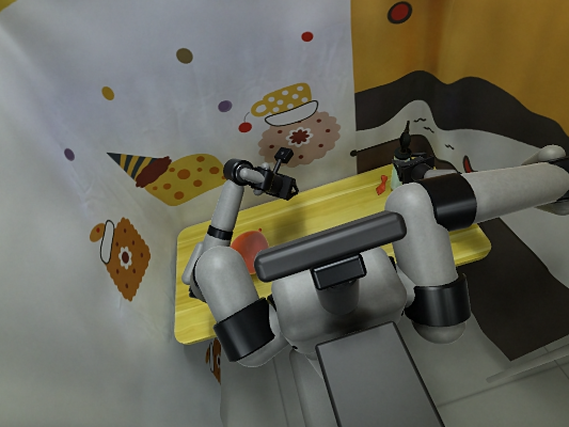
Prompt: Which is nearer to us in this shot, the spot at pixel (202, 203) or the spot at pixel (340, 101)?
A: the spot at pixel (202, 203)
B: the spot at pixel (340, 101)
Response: B

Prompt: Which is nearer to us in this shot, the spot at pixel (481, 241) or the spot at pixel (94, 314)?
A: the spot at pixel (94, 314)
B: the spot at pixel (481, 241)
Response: A

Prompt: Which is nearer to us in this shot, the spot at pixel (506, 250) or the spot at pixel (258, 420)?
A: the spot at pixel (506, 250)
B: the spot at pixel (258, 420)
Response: A

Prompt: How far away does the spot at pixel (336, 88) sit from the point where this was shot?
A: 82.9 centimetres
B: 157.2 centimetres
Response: A

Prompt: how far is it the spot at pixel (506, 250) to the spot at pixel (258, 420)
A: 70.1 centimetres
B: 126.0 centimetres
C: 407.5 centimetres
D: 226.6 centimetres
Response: B

